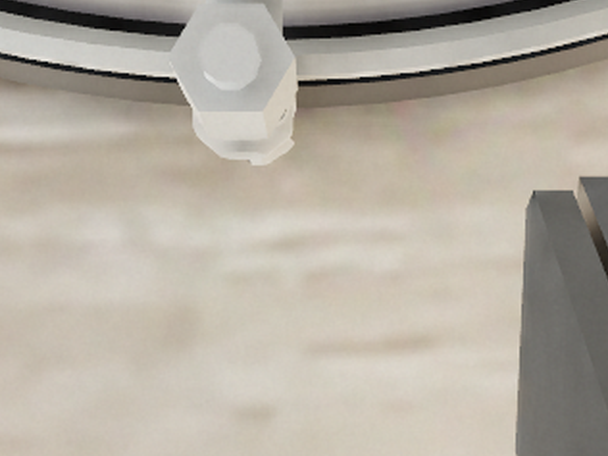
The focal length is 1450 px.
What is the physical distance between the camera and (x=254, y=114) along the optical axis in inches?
4.21

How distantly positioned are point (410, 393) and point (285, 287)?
0.79 inches

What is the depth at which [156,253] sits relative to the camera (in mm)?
180

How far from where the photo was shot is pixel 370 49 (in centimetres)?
16.3

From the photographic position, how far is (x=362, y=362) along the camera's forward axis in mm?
178

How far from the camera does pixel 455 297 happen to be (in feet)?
0.586

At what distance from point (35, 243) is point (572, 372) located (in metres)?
0.125

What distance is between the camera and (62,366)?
0.585 ft

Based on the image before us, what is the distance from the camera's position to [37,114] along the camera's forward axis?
0.598 ft

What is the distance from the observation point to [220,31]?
10.4 cm

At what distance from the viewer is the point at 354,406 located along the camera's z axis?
177mm

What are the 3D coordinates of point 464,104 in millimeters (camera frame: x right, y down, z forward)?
(20, -15, 182)

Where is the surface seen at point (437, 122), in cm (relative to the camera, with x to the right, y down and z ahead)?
(1.7, -1.3, 18.1)

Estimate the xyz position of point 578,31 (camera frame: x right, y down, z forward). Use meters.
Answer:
(0.031, -0.022, 0.164)

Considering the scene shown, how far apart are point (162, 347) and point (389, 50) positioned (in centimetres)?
4.7
